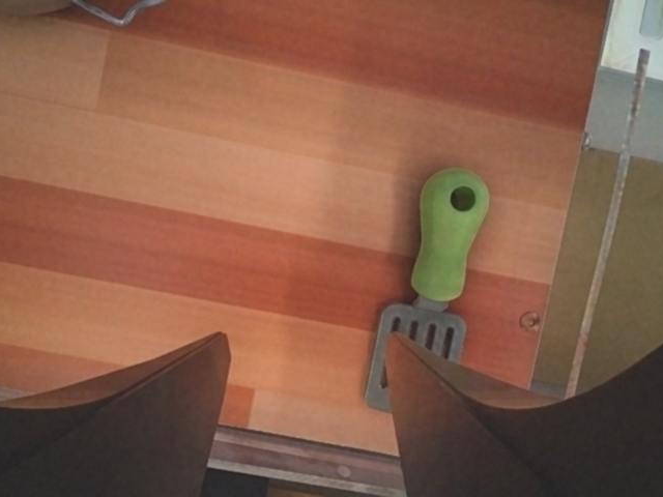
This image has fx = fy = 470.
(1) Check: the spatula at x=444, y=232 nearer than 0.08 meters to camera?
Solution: nope
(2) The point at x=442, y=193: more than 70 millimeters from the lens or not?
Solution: yep
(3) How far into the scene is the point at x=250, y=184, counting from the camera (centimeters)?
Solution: 17.4 centimeters
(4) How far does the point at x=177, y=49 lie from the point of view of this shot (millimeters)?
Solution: 170 millimeters
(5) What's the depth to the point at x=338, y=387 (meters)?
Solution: 0.179 meters
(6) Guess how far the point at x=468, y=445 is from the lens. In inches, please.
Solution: 2.6 inches
